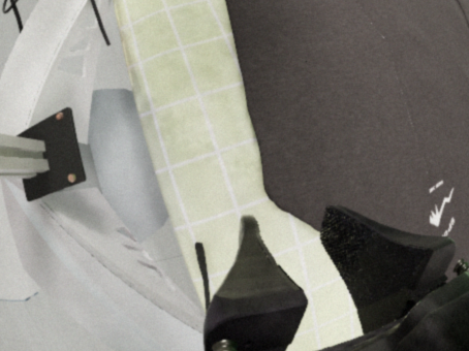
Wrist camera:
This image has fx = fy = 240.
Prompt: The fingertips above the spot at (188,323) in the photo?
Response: yes

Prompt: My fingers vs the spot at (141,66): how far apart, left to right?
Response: 9.5 centimetres left

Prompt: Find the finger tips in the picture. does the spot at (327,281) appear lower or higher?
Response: lower

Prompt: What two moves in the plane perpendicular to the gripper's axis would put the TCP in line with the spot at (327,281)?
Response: 6.6 centimetres right, then 8.7 centimetres down

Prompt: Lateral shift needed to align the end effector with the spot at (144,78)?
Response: 9.2 centimetres left

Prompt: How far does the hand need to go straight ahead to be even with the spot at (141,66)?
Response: 10.8 centimetres

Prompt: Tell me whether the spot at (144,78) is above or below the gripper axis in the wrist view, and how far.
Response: 7.5 centimetres up

